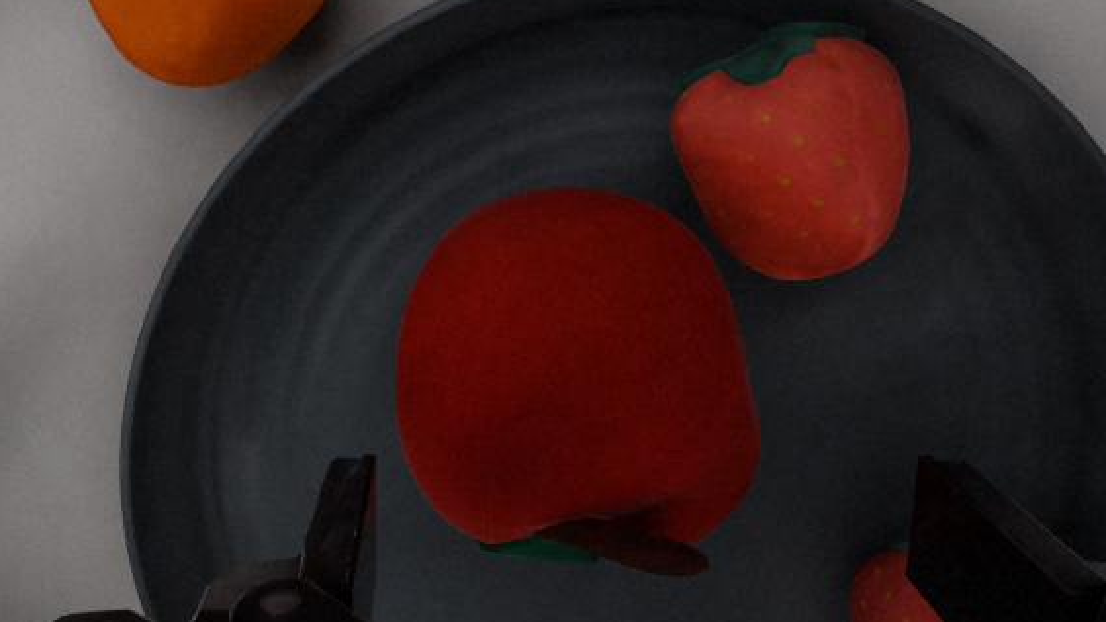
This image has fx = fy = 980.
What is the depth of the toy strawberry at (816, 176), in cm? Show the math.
True size: about 5.0 cm
Edge pixels: (750, 45), (860, 263)
Size in the image = sqrt((860 - 750)^2 + (263 - 45)^2) = 244 px
Depth = focal length * true size / size in the image = 980 * 5.0 / 244 = 20.1 cm
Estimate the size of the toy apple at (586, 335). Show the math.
True size: about 7.7 cm
Edge pixels: (559, 561), (604, 189)
Size in the image = sqrt((604 - 559)^2 + (561 - 189)^2) = 375 px
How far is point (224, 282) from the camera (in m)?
0.241
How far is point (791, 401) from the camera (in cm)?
25.5
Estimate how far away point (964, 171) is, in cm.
24.1
